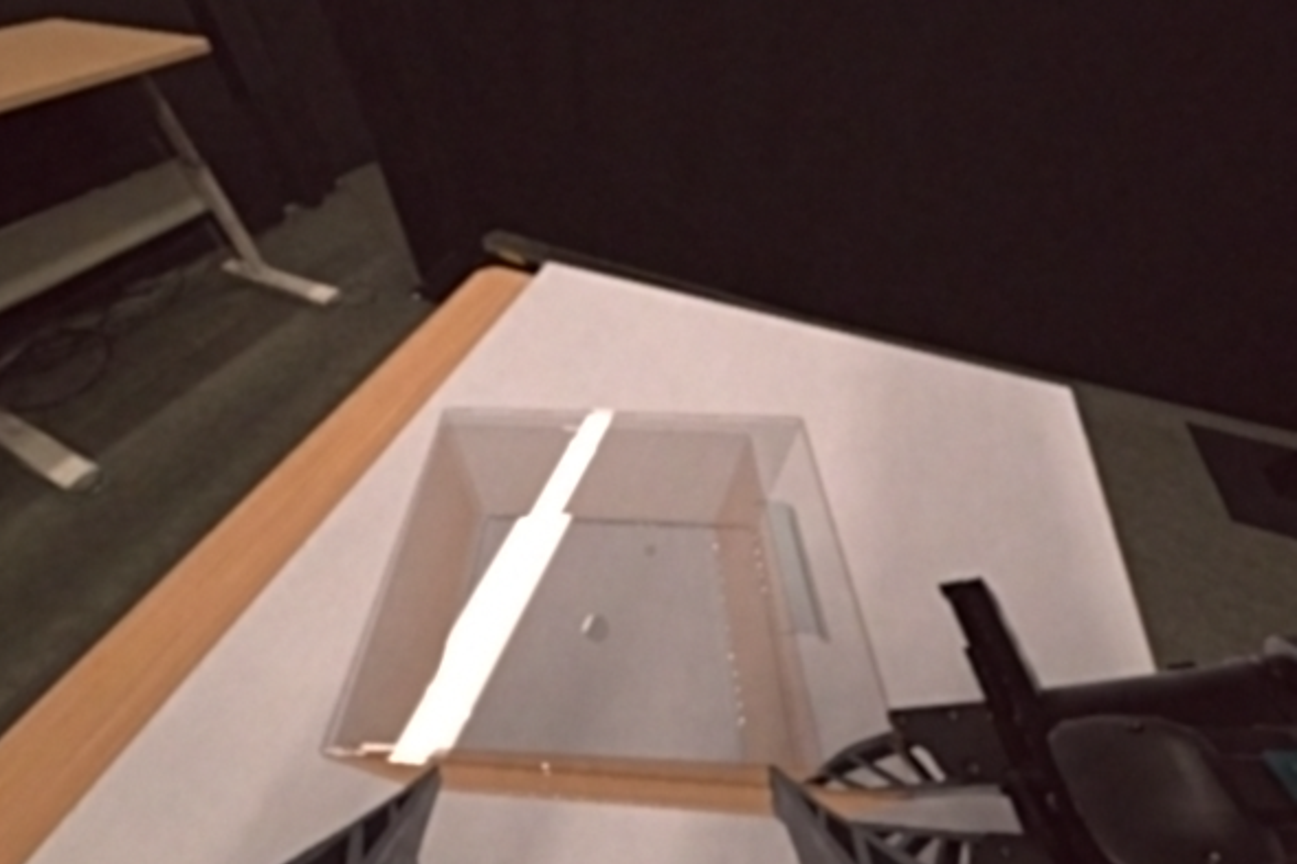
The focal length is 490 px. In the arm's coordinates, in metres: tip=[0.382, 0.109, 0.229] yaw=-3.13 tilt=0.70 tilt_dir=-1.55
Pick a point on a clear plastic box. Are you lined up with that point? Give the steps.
Clear plastic box: at (678, 581)
Going straight down, the gripper lands at: (602, 818)
Offset right in the image ≈ 0.031 m
Offset up in the image ≈ 0.069 m
Image right, in the arm's axes = (cos(yaw), sin(yaw)) = (cos(-3.13), sin(-3.13)) = (-1.000, -0.012)
Image up, in the arm's axes = (-sin(yaw), cos(yaw)) = (0.012, -1.000)
Move = offset right · image right + offset up · image up = 0.031 · (-1.000, -0.012) + 0.069 · (0.012, -1.000) = (-0.030, -0.069) m
Target = tip + move = (0.382, 0.109) + (-0.030, -0.069) = (0.352, 0.040) m
Distance to move = √((-0.030)² + (-0.069)²) = 0.075 m
Lined up (within 0.02 m)? 0.075 ≥ 0.02, so no
